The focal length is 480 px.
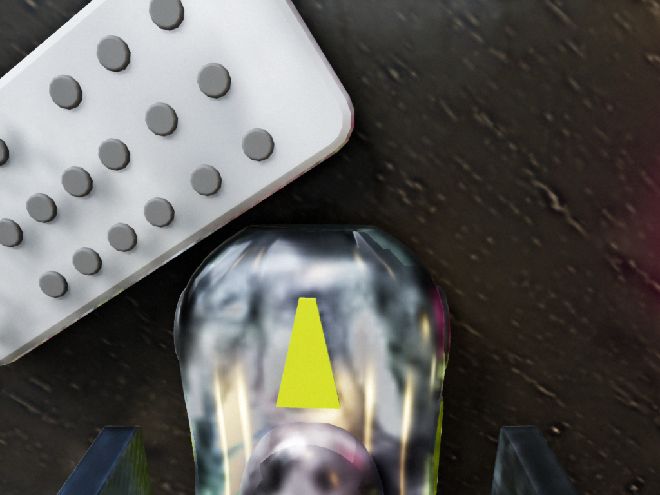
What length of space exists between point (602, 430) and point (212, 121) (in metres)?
0.112

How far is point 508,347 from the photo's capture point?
0.355ft

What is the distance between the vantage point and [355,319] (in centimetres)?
8.8

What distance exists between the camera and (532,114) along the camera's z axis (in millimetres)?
91

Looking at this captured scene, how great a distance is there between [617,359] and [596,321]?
11 millimetres

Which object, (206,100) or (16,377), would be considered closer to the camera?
(206,100)

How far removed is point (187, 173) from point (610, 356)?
0.099m

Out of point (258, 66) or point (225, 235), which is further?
point (225, 235)

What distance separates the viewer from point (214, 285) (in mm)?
89

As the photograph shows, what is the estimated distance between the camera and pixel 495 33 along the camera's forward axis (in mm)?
87

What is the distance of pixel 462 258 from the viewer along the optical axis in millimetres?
102

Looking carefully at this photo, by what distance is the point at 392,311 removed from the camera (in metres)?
0.087

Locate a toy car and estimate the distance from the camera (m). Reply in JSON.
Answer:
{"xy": [277, 382], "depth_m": 0.090}

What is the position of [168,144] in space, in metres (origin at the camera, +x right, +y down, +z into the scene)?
(-0.029, -0.019, 0.087)

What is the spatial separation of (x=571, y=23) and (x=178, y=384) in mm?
113

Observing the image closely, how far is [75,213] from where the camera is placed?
92 mm

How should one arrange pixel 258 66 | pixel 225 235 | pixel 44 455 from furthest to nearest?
1. pixel 44 455
2. pixel 225 235
3. pixel 258 66

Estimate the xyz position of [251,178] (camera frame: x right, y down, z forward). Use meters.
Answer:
(-0.014, -0.013, 0.088)
